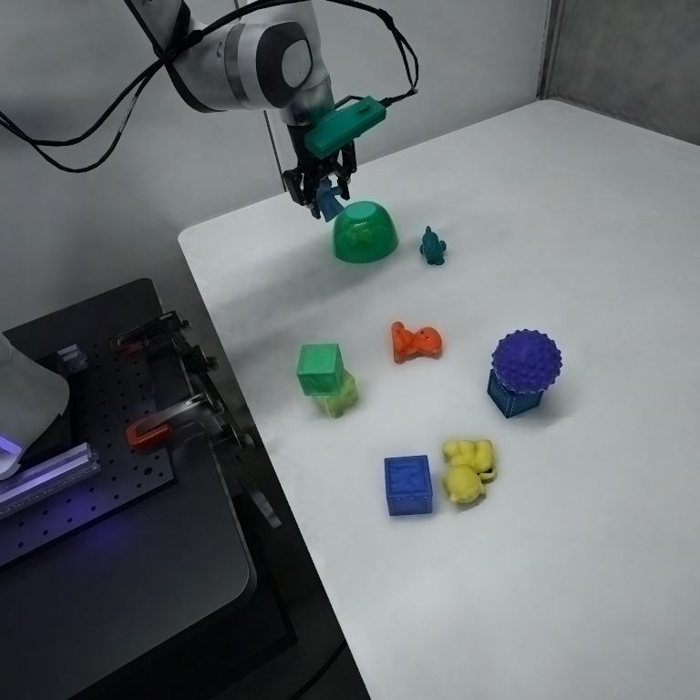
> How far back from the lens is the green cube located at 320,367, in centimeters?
I'd estimate 58.9 cm.
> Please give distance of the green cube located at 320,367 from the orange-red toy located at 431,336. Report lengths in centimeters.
approx 20.9 cm
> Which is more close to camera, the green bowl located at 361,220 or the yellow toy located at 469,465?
The yellow toy is closer.
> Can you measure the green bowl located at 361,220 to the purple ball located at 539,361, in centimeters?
Best guess: 49.7 cm.
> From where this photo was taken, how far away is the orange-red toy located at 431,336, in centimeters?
Around 69.8 cm.
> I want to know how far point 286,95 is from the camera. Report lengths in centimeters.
I'd estimate 55.0 cm.
